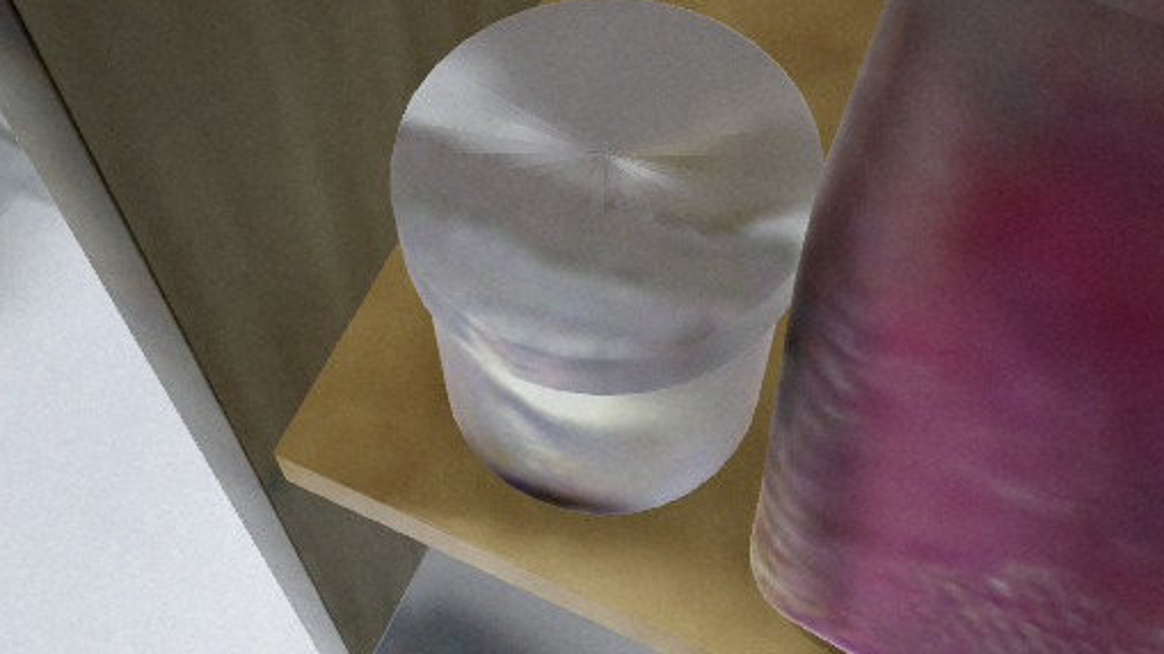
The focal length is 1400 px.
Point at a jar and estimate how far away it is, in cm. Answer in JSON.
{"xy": [598, 138], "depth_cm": 23.2}
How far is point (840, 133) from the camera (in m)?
0.149
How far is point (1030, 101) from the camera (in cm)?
11.9
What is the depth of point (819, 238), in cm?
16.1
